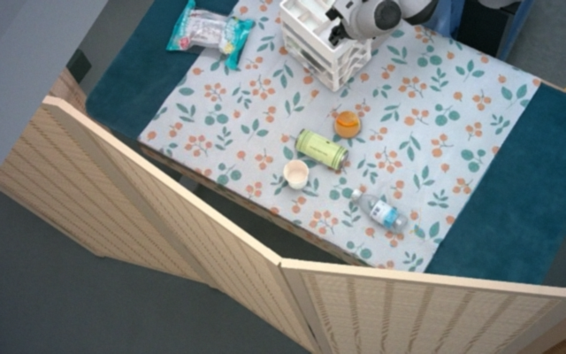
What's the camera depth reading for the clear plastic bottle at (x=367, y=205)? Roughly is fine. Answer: approx. 2.4 metres
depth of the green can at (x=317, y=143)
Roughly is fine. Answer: approx. 2.4 metres
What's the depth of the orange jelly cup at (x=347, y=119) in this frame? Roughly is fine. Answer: approx. 2.4 metres
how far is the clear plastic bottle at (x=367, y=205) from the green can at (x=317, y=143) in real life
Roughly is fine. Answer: approx. 0.2 metres
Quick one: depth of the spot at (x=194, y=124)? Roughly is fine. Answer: approx. 2.5 metres
